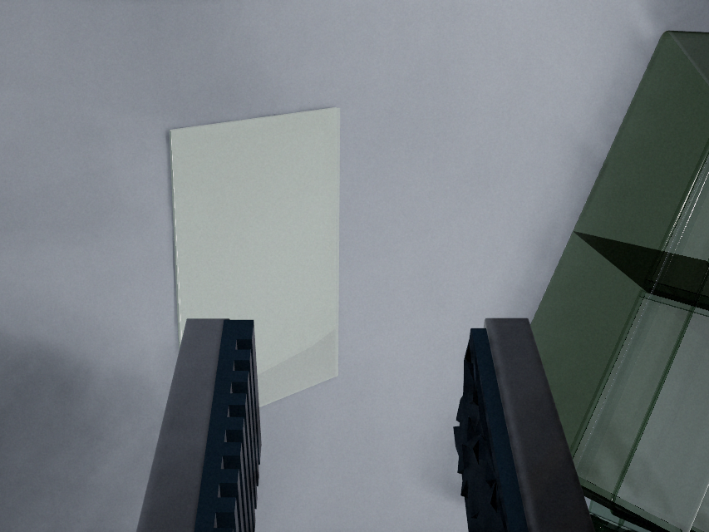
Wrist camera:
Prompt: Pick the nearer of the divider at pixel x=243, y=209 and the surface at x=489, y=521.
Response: The surface at x=489, y=521

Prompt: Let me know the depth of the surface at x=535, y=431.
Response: 11.0 centimeters

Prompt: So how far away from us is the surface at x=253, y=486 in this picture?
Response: 12.7 centimeters

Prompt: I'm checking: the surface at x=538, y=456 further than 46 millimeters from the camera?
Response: Yes

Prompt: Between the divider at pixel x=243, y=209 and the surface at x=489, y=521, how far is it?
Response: 9.2 centimeters

